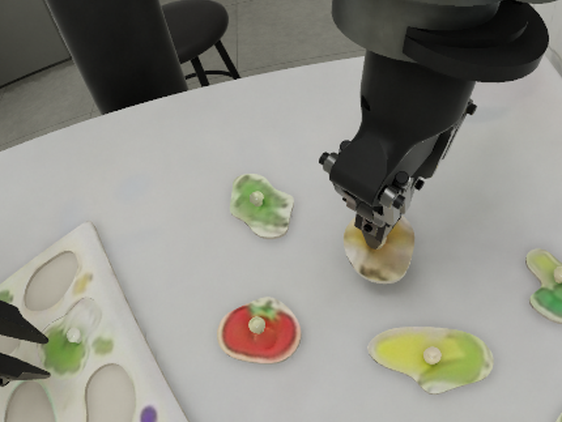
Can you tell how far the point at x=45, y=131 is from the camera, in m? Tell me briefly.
The point at x=45, y=131 sits 1.891m from the camera.
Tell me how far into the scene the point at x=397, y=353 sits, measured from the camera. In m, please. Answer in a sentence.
The range from the camera to the point at x=397, y=353 is 0.312m.
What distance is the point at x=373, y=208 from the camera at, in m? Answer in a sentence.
The picture puts the point at x=373, y=208 at a depth of 0.261m.
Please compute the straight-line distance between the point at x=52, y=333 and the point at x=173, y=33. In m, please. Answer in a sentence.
The estimated distance from the point at x=173, y=33 to the point at x=52, y=333 is 0.992m.
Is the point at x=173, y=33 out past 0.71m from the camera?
yes
